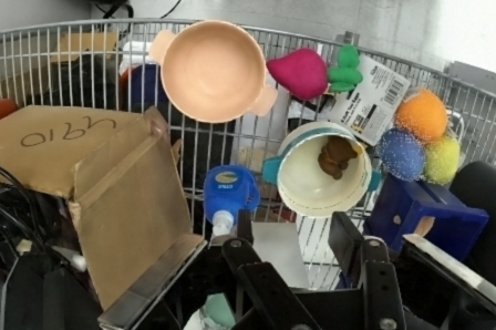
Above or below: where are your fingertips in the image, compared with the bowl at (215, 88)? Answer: below
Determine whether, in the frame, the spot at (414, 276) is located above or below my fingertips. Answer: below
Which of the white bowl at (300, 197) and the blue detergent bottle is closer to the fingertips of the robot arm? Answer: blue detergent bottle
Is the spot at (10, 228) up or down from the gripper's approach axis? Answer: down
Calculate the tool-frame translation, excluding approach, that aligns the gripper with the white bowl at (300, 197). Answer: right 5.8 cm, then down 7.9 cm
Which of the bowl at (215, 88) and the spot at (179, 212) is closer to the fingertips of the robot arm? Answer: bowl at (215, 88)
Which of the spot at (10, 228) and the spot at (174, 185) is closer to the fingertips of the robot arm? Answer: spot at (174, 185)
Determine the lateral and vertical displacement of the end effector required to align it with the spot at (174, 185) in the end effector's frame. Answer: left 12.8 cm, then down 6.0 cm
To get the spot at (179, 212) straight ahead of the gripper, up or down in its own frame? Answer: down
